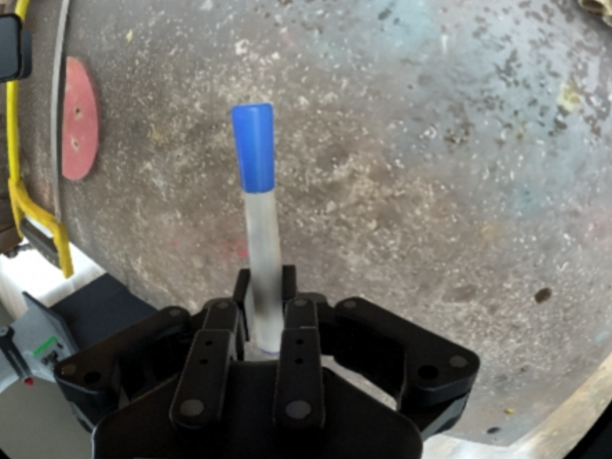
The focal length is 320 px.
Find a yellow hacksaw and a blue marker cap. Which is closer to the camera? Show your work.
Yellow hacksaw: pixel (59, 258), depth: about 38.3 cm
Blue marker cap: pixel (251, 164), depth: about 13.0 cm
Depths: 13.0 < 38.3
Closer to the camera: blue marker cap
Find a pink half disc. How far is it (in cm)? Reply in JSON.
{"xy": [88, 128], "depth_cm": 29.1}
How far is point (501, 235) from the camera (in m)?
0.17
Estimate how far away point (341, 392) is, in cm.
7.0
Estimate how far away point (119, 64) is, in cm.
25.9
